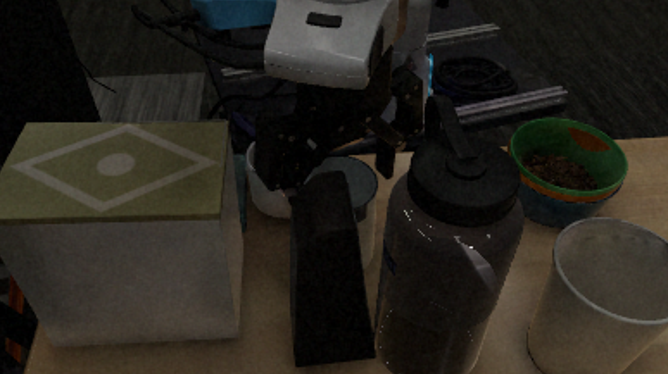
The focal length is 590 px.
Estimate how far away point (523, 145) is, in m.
0.648
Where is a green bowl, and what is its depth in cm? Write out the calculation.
Location: (535, 135)
Edges: (511, 143), (626, 171)
Size in the image = sqrt((626 - 511)**2 + (171 - 143)**2) = 118 px
True size ~ 11.8 cm
Depth = focal length * true size / size in the image = 590 * 11.8 / 118 = 59.0 cm
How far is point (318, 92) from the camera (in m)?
0.417
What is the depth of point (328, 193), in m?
0.400
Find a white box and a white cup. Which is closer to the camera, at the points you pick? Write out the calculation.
White box: pixel (100, 269), depth ~ 43.2 cm
White cup: pixel (608, 264), depth ~ 49.1 cm
Depths: 43.2 < 49.1
Answer: white box
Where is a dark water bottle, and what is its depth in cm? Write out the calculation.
Location: (446, 285)
Edges: (379, 272), (498, 299)
Size in the image = sqrt((498 - 379)**2 + (299 - 272)**2) = 122 px
True size ~ 8.6 cm
Depth = focal length * true size / size in the image = 590 * 8.6 / 122 = 41.6 cm
